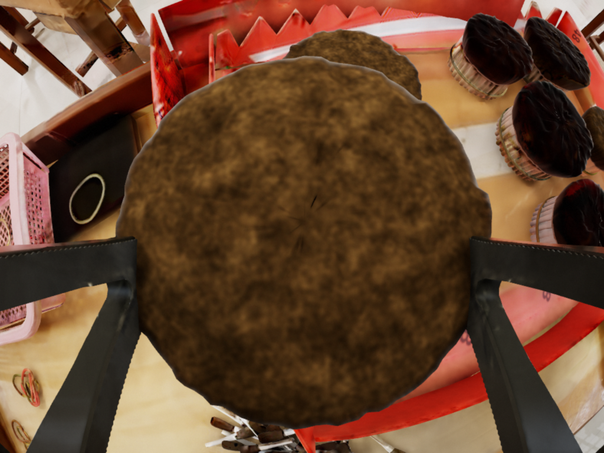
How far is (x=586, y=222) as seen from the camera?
0.12 meters

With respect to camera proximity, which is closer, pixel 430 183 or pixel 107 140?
pixel 430 183

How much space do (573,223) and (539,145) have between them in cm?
4.8

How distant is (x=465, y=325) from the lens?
2.48 inches

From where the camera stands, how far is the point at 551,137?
0.435ft

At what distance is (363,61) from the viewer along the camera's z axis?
13.8cm

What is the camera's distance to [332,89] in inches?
2.79

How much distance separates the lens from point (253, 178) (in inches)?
2.62

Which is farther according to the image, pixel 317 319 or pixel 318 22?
pixel 318 22

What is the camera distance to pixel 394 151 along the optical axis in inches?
2.67

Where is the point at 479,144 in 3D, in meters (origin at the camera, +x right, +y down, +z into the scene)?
(0.120, -0.056, 0.178)

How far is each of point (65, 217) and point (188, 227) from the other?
232mm

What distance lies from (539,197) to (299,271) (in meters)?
0.20

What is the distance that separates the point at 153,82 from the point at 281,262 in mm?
152

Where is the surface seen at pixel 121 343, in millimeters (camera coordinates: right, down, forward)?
(-39, 25, 54)

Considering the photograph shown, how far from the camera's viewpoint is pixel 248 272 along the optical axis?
62 millimetres

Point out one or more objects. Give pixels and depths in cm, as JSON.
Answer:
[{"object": "rubber band", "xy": [98, 176], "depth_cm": 21.4}, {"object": "pink plastic basket", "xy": [22, 186], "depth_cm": 15.4}]
